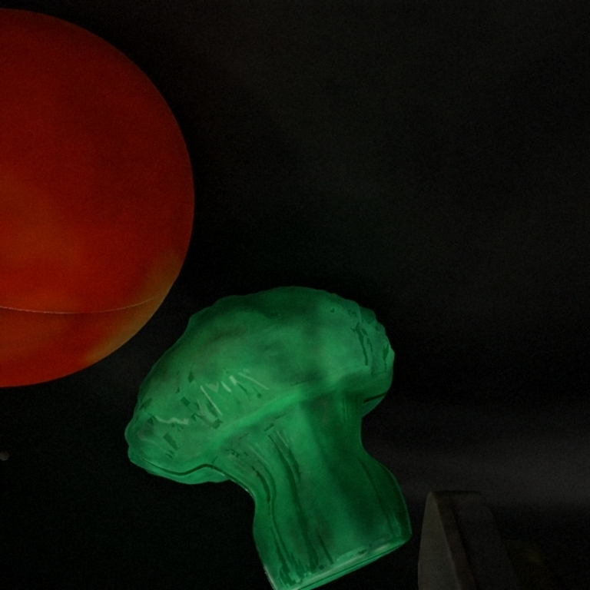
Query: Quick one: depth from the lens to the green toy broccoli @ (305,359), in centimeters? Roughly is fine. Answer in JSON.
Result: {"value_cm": 10}
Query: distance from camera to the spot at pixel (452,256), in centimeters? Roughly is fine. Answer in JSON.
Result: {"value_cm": 12}
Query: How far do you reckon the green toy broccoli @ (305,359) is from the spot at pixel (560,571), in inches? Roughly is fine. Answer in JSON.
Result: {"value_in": 4}
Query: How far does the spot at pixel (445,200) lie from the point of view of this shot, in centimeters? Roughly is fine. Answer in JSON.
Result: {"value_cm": 11}
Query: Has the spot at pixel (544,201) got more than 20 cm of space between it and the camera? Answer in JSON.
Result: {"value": false}
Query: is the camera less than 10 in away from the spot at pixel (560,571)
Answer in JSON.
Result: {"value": true}
